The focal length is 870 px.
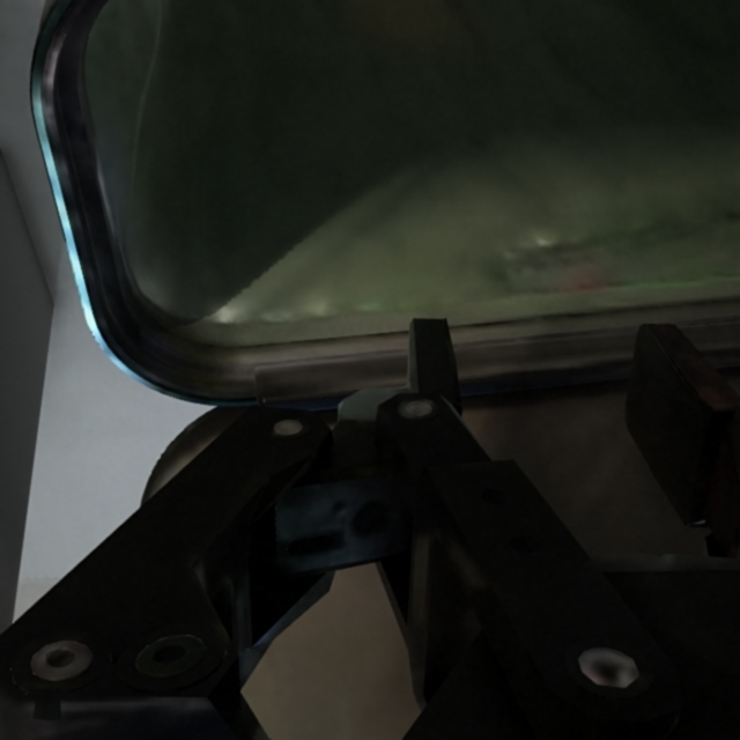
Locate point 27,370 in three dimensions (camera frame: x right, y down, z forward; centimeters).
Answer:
(-15.6, 0.0, 39.5)

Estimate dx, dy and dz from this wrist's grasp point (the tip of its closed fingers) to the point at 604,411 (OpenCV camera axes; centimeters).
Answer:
(3.2, 1.2, 6.7)

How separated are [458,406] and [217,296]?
12.7 centimetres

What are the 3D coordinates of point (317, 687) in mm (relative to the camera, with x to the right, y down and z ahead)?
(-12, 72, 196)

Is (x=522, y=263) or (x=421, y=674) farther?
(x=522, y=263)

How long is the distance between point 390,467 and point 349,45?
25.9 centimetres

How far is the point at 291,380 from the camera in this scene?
0.739 ft

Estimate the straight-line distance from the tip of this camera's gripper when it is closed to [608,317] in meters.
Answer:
0.08

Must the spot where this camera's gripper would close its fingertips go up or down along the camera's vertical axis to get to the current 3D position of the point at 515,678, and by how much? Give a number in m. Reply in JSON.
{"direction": "down", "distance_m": 0.027}

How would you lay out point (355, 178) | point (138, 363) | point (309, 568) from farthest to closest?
point (355, 178) → point (138, 363) → point (309, 568)

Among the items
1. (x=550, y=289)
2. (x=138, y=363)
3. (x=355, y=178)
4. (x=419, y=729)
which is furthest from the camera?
(x=355, y=178)

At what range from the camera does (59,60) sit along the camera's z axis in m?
0.16

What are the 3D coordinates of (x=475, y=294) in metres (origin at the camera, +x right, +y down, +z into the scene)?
(0.030, -0.022, 0.248)

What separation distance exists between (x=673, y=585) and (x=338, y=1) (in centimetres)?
31.7

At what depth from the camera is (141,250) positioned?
22.8 centimetres

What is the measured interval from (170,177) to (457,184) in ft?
0.30

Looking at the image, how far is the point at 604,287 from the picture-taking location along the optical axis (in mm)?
253

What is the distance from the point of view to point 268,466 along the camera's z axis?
0.11m

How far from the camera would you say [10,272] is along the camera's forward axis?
0.39 metres

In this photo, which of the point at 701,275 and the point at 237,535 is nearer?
the point at 237,535

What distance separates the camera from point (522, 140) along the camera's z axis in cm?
29.9

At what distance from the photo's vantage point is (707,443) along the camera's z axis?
0.439 ft

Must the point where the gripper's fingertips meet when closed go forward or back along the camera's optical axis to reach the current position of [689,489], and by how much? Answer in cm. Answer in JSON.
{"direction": "back", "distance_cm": 3.2}

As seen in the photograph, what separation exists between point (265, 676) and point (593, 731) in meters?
0.14

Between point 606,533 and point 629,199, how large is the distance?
4.56 inches

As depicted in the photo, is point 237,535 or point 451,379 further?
point 451,379

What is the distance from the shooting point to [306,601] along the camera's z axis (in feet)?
0.40
